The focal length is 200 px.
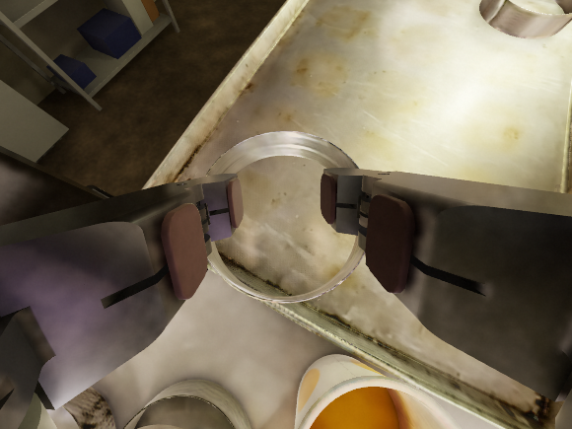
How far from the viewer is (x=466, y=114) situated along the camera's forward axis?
290 mm

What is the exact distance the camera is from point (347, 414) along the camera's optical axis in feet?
0.597

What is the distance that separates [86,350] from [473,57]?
51.2cm

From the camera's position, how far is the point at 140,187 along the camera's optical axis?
4.058 feet

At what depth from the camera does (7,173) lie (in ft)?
0.662

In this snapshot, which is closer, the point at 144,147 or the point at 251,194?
the point at 251,194

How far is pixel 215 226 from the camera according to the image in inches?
4.31

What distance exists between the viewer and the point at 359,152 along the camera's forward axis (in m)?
0.271

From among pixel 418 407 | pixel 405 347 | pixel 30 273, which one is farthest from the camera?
pixel 405 347

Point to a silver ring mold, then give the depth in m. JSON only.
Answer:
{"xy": [241, 157], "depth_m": 0.166}

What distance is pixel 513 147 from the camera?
10.75 inches

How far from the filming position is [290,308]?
191 millimetres

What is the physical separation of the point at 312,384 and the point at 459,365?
14.5cm

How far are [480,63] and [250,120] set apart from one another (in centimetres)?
36.2

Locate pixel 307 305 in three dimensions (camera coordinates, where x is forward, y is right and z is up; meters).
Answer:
(0.210, 0.020, -0.095)

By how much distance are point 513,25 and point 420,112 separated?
0.219 meters

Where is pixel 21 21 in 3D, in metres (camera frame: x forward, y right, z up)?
(0.963, -1.410, 1.023)

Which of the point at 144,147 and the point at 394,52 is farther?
the point at 144,147
